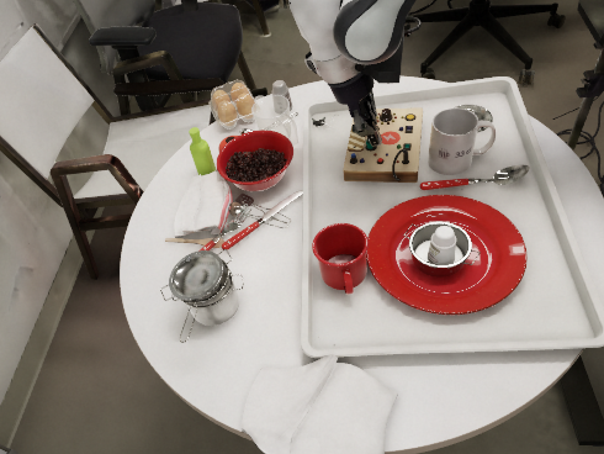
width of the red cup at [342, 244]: 3.2 inches
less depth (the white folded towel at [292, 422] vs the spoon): the white folded towel
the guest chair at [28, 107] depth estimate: 65.6 inches
